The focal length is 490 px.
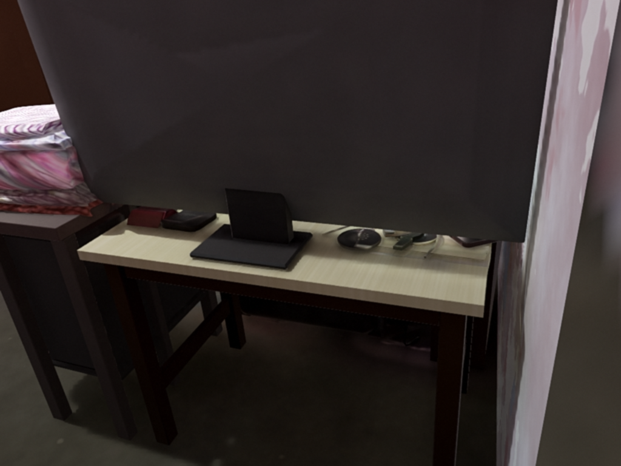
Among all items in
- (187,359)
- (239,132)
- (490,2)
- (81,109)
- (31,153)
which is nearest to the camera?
(490,2)

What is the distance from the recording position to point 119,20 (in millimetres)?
802

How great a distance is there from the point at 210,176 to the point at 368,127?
1.038 ft

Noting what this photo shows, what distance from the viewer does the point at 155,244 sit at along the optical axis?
3.246 feet

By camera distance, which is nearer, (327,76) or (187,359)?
(327,76)

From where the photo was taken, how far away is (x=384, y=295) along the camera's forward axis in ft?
2.56

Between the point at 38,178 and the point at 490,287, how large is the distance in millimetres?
1085

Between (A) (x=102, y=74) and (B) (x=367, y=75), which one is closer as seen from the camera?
(B) (x=367, y=75)

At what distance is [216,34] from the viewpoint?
0.75 metres

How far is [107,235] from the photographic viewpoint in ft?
3.44

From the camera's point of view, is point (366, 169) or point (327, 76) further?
point (366, 169)

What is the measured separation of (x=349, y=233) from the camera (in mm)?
946

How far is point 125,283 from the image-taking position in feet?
3.38

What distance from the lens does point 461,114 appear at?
0.68 metres

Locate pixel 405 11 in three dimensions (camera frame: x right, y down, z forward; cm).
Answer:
(12.4, -28.8, 64.3)

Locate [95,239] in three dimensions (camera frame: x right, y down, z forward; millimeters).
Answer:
(-450, 15, 1032)

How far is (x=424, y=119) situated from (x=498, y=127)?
0.338 ft

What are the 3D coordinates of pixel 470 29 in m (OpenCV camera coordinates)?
(0.204, -0.258, 0.626)

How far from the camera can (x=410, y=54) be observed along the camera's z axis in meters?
0.67

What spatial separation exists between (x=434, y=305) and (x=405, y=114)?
0.949 feet

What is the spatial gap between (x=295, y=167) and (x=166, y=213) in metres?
0.38

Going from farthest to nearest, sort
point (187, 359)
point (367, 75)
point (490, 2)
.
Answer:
point (187, 359), point (367, 75), point (490, 2)

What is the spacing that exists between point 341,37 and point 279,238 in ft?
1.23
